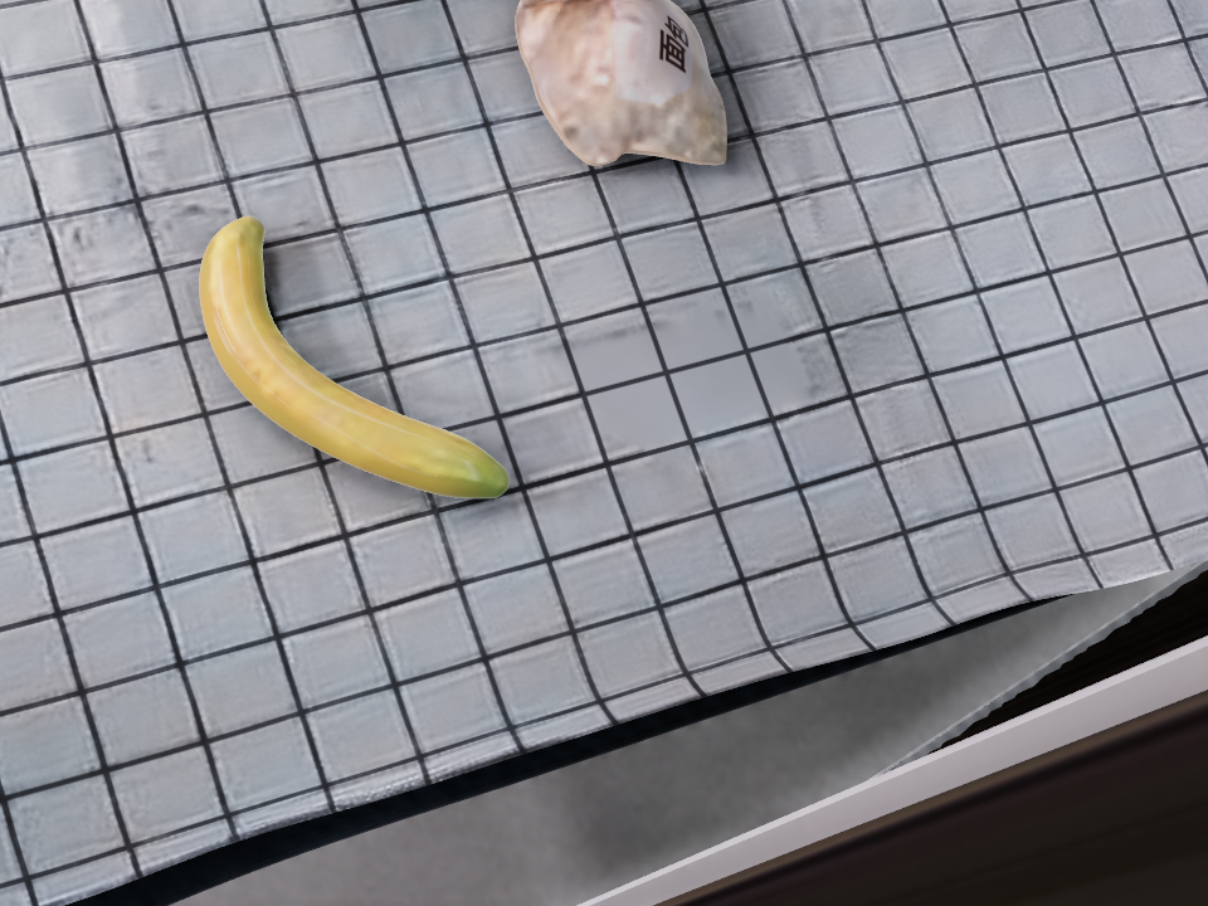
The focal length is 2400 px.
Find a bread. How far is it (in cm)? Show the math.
Position in the image: (644, 55)
Edges: (532, 83), (714, 83)
Size in the image = 714 - 532 = 182 px
Actual size ≈ 10.0 cm
Depth = focal length · actual size / size in the image = 2400 · 10.0 / 182 = 131.9 cm
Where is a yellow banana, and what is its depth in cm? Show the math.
Position in the image: (345, 420)
Edges: (202, 259), (436, 494)
Size in the image = √((436 - 202)² + (494 - 259)²) = 332 px
Actual size ≈ 15.9 cm
Depth = focal length · actual size / size in the image = 2400 · 15.9 / 332 = 114.9 cm
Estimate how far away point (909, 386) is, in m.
1.26
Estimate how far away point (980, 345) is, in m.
1.28
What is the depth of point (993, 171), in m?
1.32
